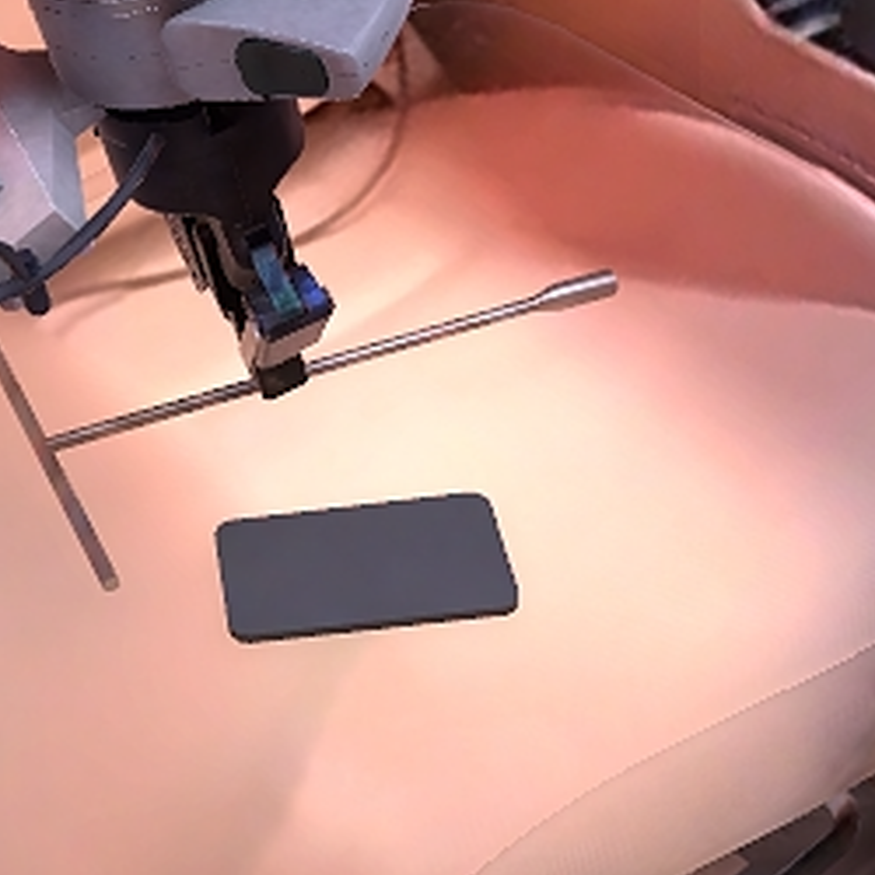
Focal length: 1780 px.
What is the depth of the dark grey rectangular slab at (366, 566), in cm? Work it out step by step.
Physical size ≈ 12.1 cm
Endpoints: (220, 583), (506, 551)
Size in the image = √((506 − 220)² + (583 − 551)²) = 288 px
Depth = focal length × physical size ÷ size in the image = 1780 × 12.1 ÷ 288 = 74.8 cm
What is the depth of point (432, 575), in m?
0.74
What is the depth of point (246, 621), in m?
0.72
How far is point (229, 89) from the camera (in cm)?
59.9
